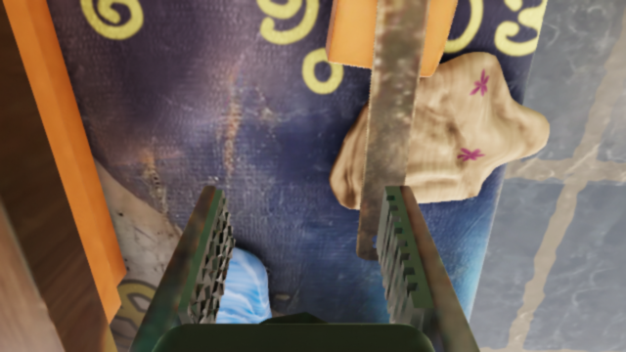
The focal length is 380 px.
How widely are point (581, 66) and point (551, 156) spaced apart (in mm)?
259

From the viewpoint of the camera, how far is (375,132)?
0.203 metres

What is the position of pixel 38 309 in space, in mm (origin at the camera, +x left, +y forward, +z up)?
(100, 137, -49)

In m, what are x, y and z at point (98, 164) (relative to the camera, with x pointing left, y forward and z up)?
(0.149, 0.260, 0.008)

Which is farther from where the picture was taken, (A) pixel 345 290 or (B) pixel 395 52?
(A) pixel 345 290

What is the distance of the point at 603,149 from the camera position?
1082 millimetres

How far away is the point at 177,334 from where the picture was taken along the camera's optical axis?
31mm

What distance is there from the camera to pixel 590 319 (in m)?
1.375

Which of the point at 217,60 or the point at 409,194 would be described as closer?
the point at 409,194

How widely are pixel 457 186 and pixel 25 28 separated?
10.03 inches

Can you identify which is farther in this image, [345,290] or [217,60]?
[345,290]

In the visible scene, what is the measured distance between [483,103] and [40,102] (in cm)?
23.9

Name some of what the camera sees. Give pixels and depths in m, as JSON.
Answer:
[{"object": "orange wooden block", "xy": [350, 16], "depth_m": 0.179}]

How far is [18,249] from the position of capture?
12.5cm

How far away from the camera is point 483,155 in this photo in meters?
0.232

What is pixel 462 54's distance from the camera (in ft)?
0.728

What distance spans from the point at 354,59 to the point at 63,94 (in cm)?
17.7

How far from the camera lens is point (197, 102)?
238 mm
